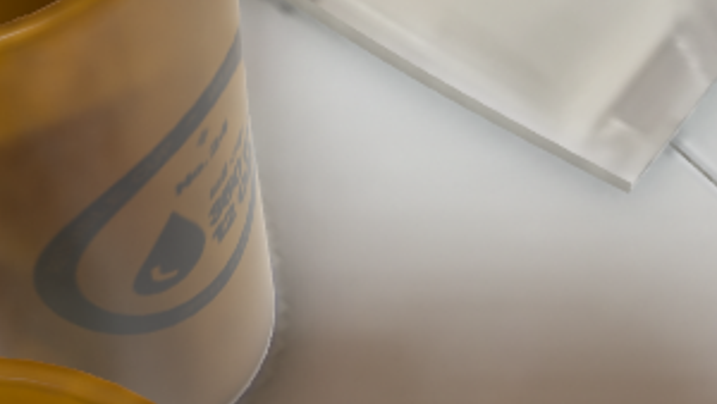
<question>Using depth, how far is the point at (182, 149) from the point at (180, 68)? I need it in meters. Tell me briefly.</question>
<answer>Looks like 0.018 meters.</answer>
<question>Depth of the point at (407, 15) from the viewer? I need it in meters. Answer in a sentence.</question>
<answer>The camera is 0.346 meters from the point at (407, 15).</answer>
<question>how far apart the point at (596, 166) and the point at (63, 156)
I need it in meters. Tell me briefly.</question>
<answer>0.144 meters or so.</answer>
